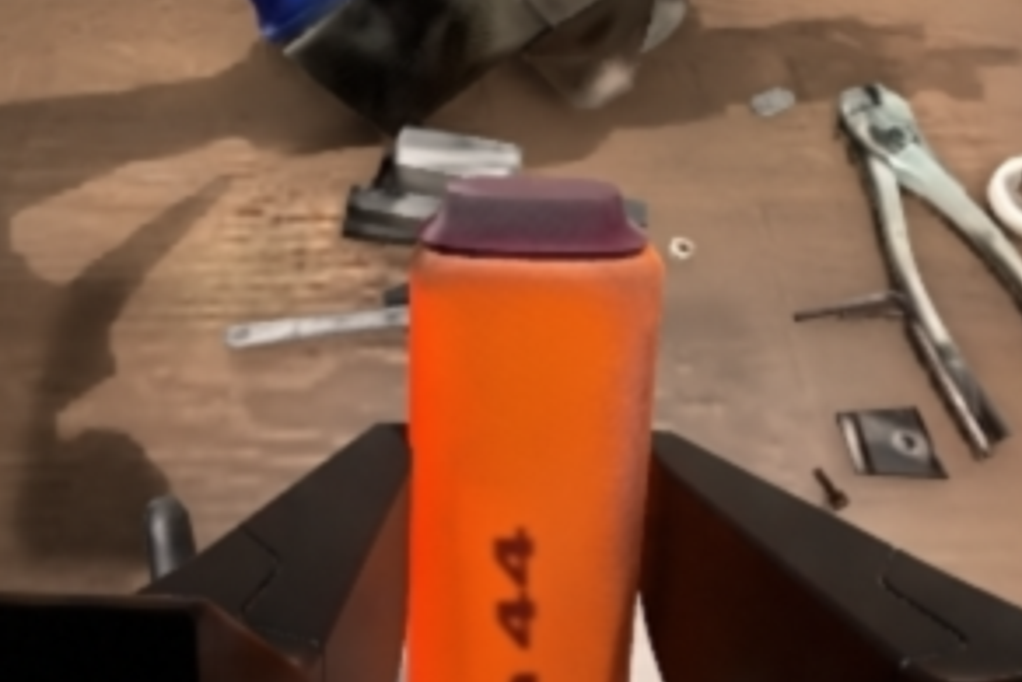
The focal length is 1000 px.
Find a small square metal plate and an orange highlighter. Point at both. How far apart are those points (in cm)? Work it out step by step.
Small square metal plate: at (880, 438), depth ≈ 26.8 cm
Orange highlighter: at (523, 281), depth ≈ 8.9 cm
Offset across the image ≈ 12.6 cm
Depth offset = 26.8 - 8.9 = 17.9 cm
Distance = √(offset across the image² + depth offset²) = √(12.6² + 17.9²) = 21.9 cm
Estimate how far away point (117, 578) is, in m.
0.247
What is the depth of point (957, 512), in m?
0.260
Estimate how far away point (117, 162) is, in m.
0.324
